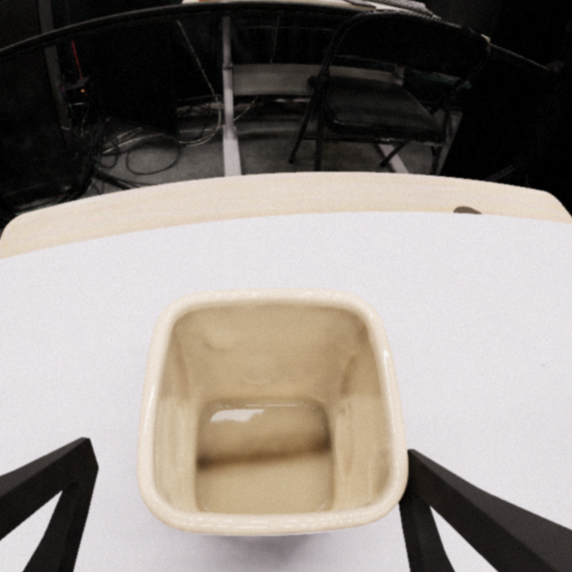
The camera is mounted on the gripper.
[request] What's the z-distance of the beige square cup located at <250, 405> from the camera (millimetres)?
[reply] 205 millimetres
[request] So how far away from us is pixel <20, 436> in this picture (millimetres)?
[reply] 179 millimetres
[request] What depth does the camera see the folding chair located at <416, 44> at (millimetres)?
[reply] 764 millimetres
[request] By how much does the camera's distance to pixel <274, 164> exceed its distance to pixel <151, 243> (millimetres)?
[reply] 1198 millimetres
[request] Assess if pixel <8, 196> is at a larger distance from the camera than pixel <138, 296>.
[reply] yes
